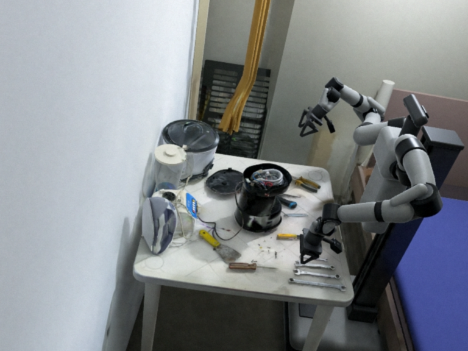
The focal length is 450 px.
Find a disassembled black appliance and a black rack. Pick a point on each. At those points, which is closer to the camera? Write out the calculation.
Disassembled black appliance: at (265, 188), depth ≈ 174.0 cm
Black rack: at (244, 145), depth ≈ 325.9 cm
Depths: 174.0 < 325.9
Answer: disassembled black appliance
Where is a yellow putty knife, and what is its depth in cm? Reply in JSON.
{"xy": [225, 253], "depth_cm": 174.7}
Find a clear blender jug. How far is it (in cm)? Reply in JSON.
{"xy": [174, 173], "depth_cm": 182.4}
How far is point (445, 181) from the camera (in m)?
2.998
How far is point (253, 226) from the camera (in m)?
1.839
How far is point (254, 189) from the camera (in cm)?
172.7
